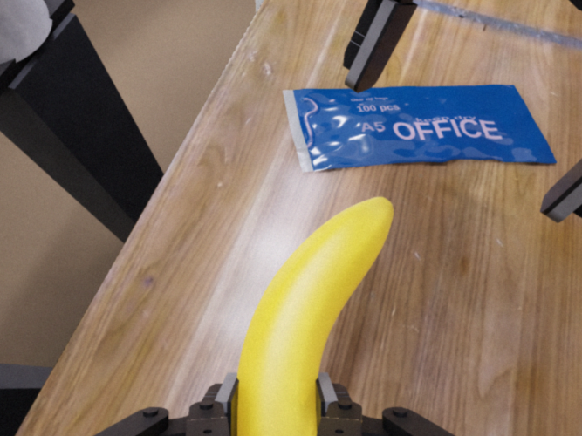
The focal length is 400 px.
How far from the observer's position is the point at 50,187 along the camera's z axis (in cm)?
138.6

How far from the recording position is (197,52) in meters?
1.644

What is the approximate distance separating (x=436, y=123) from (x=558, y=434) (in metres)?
0.323

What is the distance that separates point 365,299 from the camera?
0.388m

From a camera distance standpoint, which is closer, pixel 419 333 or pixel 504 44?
pixel 419 333

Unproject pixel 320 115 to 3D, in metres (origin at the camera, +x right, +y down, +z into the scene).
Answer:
(0.035, -0.122, 0.466)

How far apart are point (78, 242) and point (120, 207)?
0.618 metres

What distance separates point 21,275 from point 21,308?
0.356ft

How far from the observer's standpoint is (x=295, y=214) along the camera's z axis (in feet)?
1.382

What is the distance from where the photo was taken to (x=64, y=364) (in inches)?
14.13

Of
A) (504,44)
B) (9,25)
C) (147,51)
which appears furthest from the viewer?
(147,51)

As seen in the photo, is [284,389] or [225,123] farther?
[225,123]

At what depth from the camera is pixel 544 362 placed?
0.370m

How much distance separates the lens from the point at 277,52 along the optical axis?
1.673 ft

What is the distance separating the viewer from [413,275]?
0.399 metres

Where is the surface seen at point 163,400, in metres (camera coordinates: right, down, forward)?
(-0.112, 0.160, 0.350)

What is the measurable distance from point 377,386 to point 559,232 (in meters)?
0.254
